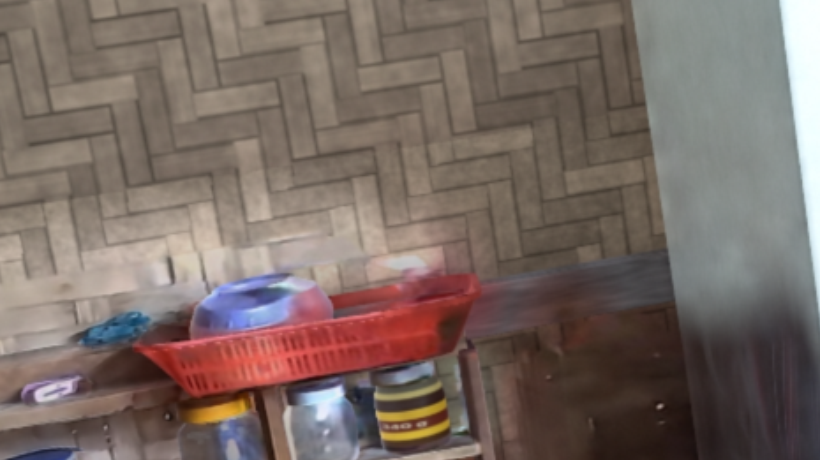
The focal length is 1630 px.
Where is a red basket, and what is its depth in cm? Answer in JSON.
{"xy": [351, 349], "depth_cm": 156.1}
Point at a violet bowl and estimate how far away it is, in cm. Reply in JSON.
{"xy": [274, 309], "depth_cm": 154.5}
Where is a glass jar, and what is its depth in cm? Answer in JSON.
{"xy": [321, 443], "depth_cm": 164.1}
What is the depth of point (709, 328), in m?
1.589
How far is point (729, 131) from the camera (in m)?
1.385
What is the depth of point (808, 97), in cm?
120.8
